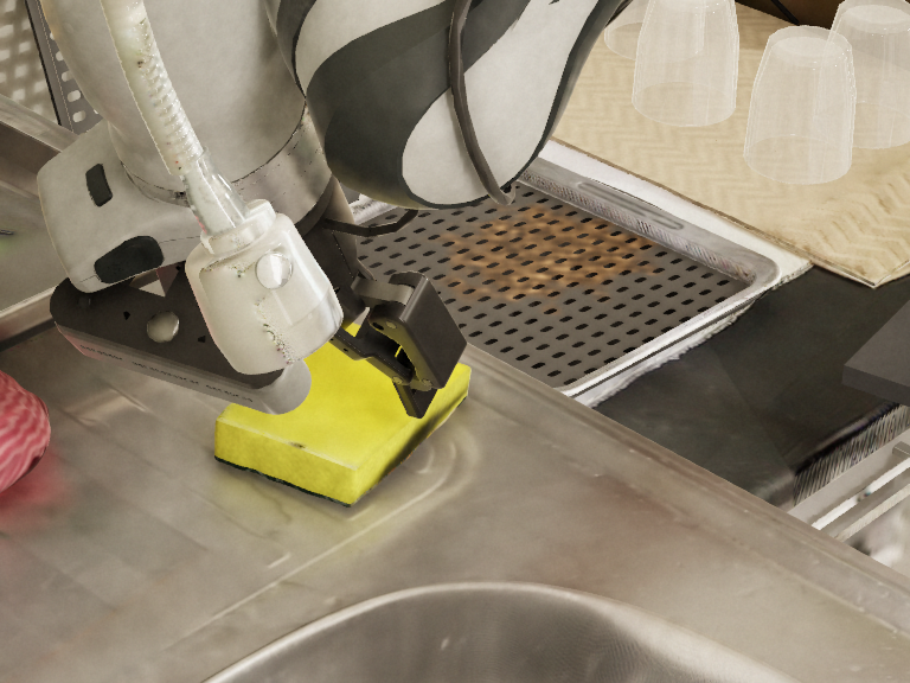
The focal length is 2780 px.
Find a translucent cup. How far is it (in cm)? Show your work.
Pixel: (694, 49)
Edge pixels: (636, 59), (737, 64)
Apparent span = √((737 − 636)² + (64 − 59)²) = 101 px
Real span ≈ 7.3 cm
Depth = focal length × real span / apparent span = 2780 × 7.3 / 101 = 200.9 cm
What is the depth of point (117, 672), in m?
1.242
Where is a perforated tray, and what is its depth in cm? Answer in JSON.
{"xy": [686, 243], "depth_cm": 182.2}
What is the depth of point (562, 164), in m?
1.952
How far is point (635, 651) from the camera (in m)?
1.296
